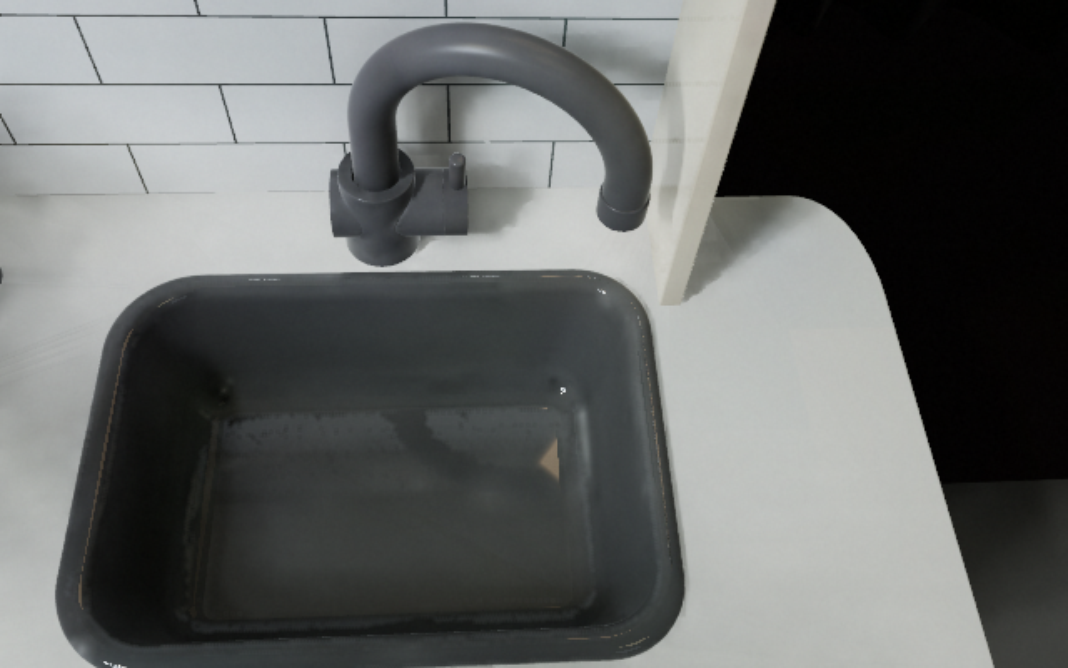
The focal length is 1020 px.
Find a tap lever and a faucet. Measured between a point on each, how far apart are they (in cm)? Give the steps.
Tap lever: at (458, 172), depth: about 44.2 cm
Faucet: at (379, 221), depth: about 45.1 cm
Difference in the image plane: about 4.1 cm
Depth difference = 45.1 - 44.2 = 0.9 cm
Straight-line distance = sqrt(difference in the image plane^2 + depth difference^2) = sqrt(4.1^2 + 0.9^2) = 4.2 cm
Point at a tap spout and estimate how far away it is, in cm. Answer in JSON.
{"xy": [384, 92], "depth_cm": 39.0}
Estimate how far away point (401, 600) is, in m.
0.458
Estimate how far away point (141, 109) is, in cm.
44.9
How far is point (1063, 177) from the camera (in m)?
1.267
